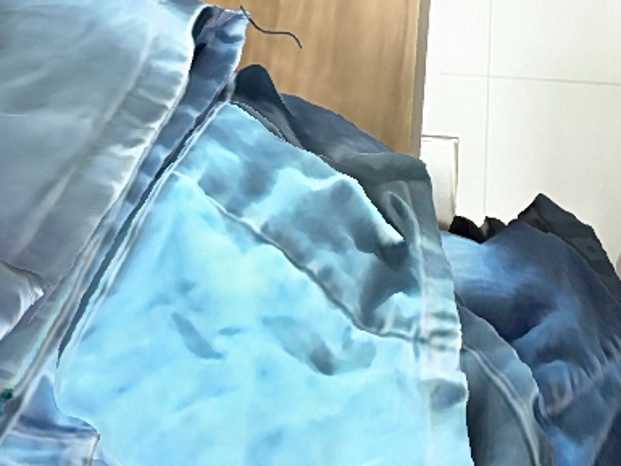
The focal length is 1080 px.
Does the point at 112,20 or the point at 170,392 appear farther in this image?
the point at 112,20

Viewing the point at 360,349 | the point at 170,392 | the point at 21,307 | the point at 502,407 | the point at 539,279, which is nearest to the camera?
the point at 21,307

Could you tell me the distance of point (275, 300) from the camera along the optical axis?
397 mm

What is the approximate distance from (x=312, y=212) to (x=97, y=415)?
0.387 feet

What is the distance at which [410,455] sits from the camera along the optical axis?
1.277ft

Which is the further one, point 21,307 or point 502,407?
point 502,407

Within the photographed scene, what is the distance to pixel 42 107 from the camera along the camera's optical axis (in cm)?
38.2

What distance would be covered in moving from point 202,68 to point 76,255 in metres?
0.114

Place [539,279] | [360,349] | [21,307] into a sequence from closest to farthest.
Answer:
[21,307] < [360,349] < [539,279]

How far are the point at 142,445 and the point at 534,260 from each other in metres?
0.238

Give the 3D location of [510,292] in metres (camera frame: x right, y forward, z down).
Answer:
(0.090, 0.484, 0.027)

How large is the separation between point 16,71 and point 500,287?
0.229 meters

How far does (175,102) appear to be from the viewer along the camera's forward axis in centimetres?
40.8

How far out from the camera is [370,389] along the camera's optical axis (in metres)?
0.398

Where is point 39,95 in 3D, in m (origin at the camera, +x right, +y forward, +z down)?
(-0.098, 0.388, -0.050)

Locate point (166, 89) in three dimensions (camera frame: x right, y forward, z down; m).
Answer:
(-0.054, 0.405, -0.054)

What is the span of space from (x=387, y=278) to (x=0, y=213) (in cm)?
15.2

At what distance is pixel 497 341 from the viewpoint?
45.0 cm

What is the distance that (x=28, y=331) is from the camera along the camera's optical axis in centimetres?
34.3

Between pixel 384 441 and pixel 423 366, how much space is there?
0.112 feet

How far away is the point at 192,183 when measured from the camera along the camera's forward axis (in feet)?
1.290

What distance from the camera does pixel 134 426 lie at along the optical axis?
35.9cm

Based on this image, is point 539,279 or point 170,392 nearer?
point 170,392
